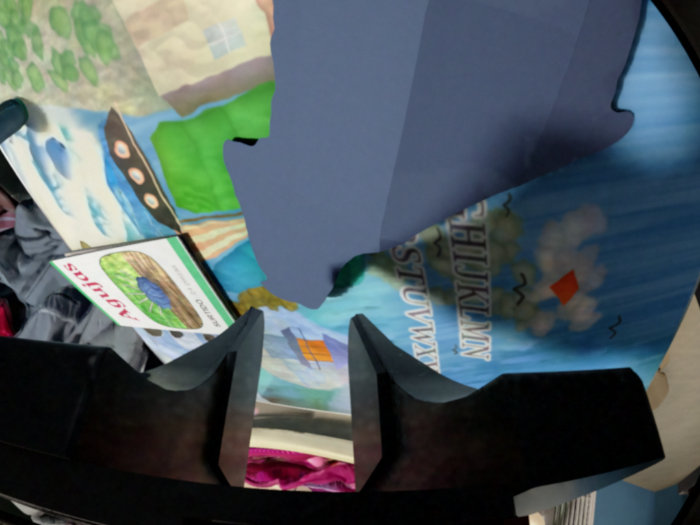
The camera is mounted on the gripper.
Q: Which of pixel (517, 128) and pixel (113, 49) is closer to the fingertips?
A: Pixel (517, 128)
